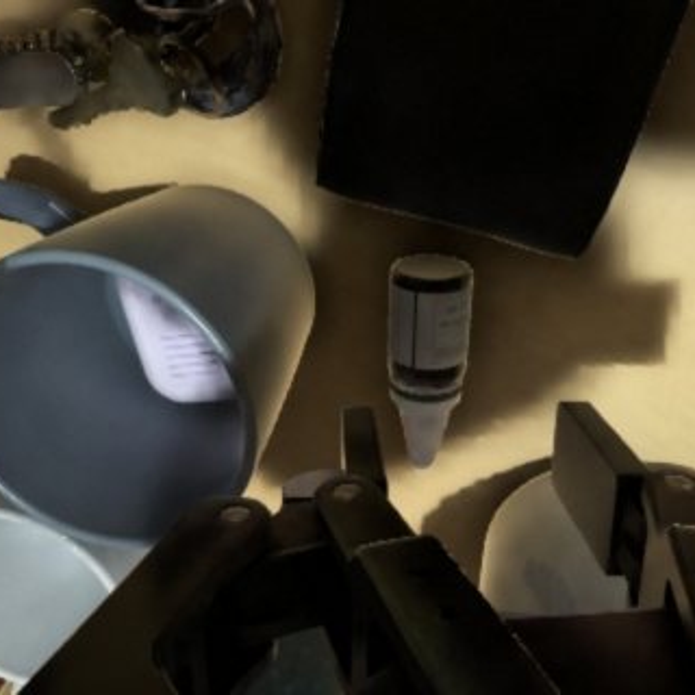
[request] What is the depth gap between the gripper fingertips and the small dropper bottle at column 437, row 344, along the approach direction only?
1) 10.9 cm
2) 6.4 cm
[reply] 2
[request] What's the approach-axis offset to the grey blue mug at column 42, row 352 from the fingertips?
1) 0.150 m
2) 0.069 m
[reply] 2
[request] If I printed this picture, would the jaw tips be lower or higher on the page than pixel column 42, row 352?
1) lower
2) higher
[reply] 1
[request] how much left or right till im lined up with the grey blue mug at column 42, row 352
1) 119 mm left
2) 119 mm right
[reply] 1
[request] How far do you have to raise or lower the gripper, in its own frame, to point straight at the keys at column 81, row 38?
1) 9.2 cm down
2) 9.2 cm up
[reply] 2
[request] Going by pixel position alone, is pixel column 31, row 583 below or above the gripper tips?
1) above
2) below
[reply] 2
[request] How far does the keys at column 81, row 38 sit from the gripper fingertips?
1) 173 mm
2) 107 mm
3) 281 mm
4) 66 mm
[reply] 1
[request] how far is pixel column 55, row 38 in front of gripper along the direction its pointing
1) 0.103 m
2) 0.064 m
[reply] 1
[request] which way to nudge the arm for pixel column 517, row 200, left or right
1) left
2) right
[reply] 2
